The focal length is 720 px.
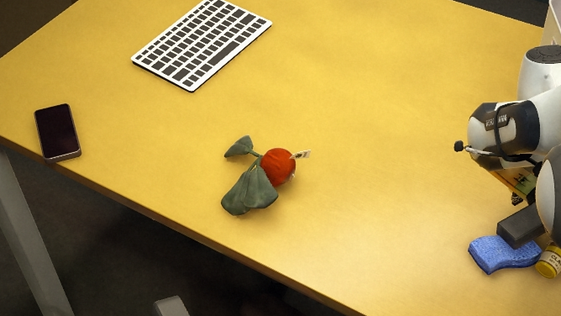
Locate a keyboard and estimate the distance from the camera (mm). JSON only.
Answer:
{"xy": [225, 25], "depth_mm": 1726}

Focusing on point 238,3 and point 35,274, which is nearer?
point 238,3

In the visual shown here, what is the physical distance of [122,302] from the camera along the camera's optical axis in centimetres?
239.1

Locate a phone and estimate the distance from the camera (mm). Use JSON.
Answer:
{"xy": [62, 144], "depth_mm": 1450}

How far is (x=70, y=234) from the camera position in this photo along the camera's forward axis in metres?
2.598

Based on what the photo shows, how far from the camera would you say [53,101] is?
61.62 inches

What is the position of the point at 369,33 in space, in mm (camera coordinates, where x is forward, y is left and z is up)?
(1718, -212, 298)

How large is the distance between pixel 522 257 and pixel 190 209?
1.982 feet

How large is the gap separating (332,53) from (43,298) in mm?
1122

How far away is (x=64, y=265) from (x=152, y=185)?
1.260m

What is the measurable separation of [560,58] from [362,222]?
469 millimetres

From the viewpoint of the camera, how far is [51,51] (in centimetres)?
168.4

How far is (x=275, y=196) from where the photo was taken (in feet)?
4.230

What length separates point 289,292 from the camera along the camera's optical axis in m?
2.400

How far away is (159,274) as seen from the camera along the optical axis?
2466mm

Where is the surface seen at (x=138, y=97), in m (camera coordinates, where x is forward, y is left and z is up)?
(1.569, 0.311, 0.131)

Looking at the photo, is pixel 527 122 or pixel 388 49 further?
pixel 388 49

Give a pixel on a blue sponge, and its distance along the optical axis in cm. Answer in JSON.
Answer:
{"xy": [490, 256], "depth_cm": 124.1}

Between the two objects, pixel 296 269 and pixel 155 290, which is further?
pixel 155 290

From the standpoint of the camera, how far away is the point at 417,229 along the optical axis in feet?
4.307
